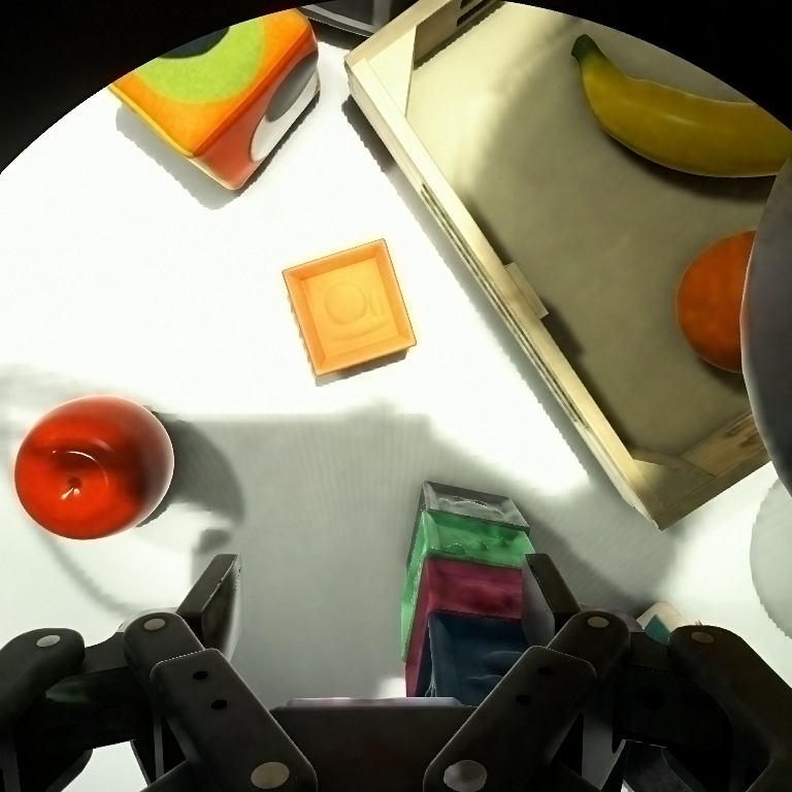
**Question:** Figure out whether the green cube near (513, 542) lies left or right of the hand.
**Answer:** Right!

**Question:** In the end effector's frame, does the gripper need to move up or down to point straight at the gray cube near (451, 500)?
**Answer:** Down

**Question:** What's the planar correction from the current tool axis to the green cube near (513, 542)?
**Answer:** 0.062 m to the right / 0.043 m down

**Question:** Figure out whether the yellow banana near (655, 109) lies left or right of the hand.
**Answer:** Right!

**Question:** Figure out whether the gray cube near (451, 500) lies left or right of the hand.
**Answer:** Right!

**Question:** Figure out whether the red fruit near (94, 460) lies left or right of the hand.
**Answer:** Left!

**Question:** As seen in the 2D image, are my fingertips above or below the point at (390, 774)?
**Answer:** Above

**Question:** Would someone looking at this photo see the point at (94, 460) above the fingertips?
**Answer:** Yes

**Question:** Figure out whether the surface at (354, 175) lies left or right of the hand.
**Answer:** Left!

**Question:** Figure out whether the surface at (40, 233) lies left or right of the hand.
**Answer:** Left!

